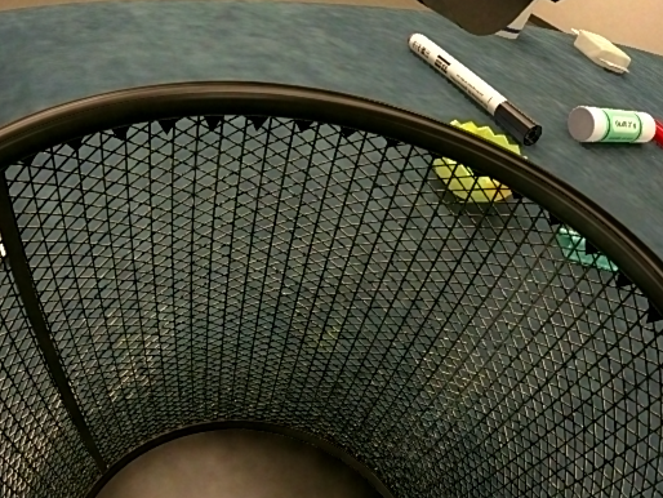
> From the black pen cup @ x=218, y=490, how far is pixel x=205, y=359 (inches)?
Approximately 1.5 inches.
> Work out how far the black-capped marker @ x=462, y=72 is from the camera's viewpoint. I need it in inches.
Approximately 12.7 inches.
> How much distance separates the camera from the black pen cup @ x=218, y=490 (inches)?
Approximately 4.3 inches.
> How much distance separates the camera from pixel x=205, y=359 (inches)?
Approximately 3.8 inches.
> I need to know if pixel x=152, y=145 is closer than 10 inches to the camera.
Yes.
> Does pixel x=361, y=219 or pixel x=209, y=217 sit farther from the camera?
Pixel x=209, y=217.
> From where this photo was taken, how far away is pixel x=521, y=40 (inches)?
Approximately 19.3 inches.
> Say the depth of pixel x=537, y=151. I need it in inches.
Approximately 11.3 inches.
